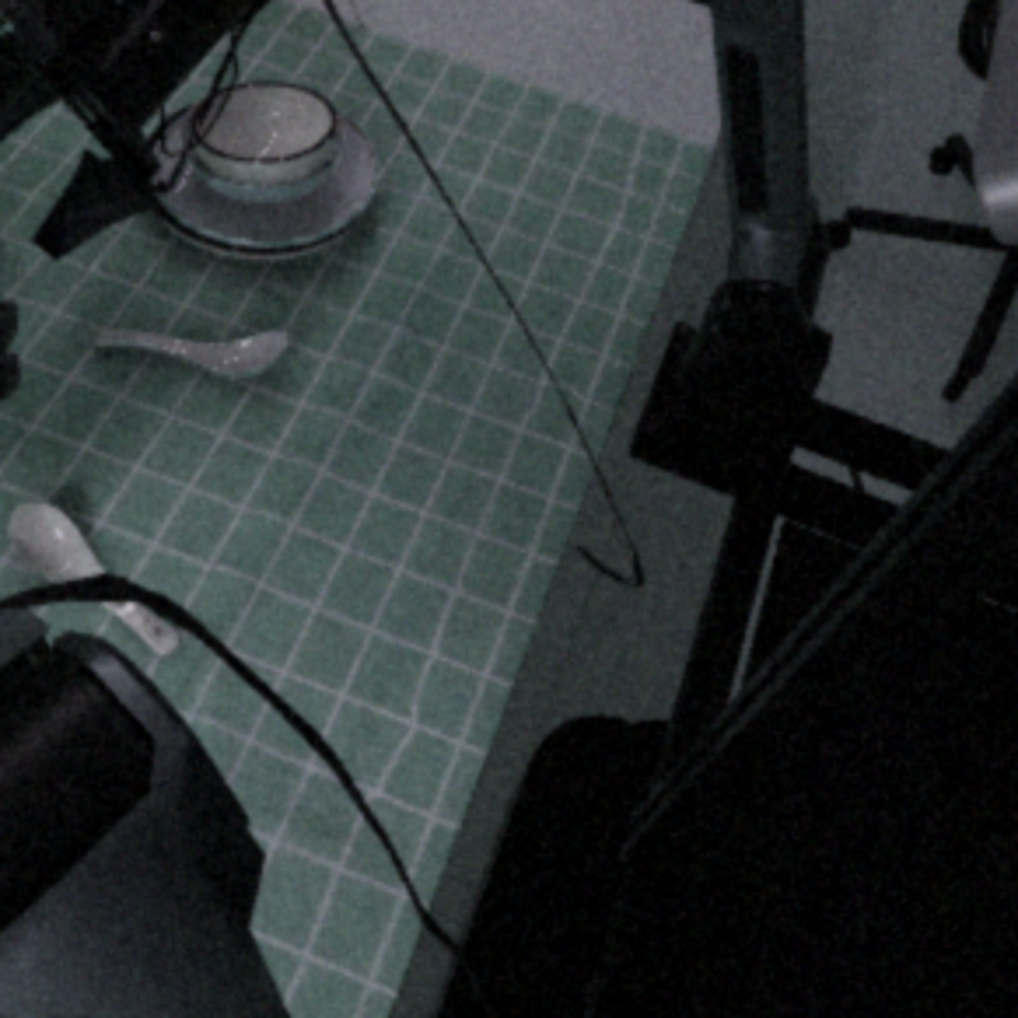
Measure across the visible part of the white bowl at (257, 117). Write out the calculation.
True size ≈ 11.3 cm
Edge pixels: (188, 132), (339, 132)
Size in the image = 339 - 188 = 151 px
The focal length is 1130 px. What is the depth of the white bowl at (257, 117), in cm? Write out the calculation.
Depth = focal length · true size / size in the image = 1130 · 11.3 / 151 = 84.6 cm
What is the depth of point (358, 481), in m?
0.781
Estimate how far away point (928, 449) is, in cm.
89.4
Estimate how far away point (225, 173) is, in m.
0.842
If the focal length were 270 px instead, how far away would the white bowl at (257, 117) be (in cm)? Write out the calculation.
Depth = focal length · true size / size in the image = 270 · 11.3 / 151 = 20.2 cm
